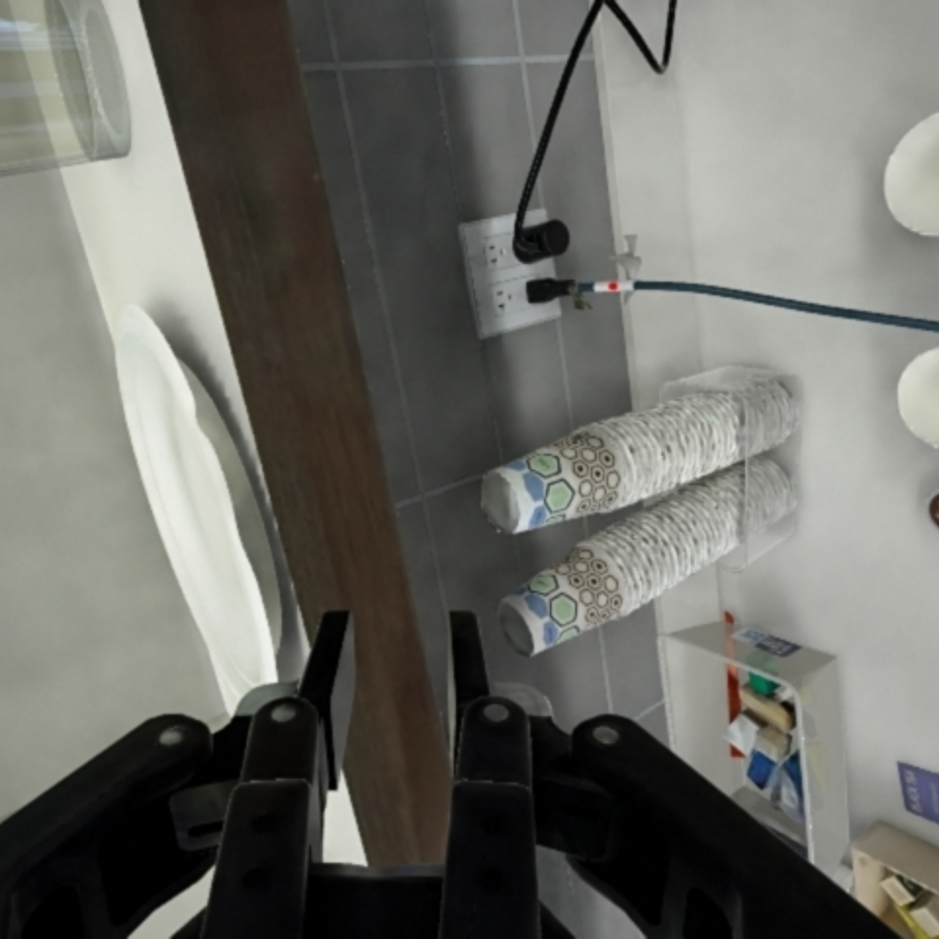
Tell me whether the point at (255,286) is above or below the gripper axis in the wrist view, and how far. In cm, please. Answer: 7.9 up
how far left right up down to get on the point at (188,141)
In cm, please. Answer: 8.3 to the left; 13.2 up
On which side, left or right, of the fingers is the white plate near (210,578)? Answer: left
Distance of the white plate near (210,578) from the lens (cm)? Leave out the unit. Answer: 45.6
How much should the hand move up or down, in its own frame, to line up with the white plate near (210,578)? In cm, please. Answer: 10.8 down
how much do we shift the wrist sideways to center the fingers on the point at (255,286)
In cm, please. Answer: 6.3 to the left
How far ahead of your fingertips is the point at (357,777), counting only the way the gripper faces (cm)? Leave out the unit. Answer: 13.3
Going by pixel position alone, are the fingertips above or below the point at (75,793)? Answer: above
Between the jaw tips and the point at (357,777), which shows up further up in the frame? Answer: the jaw tips
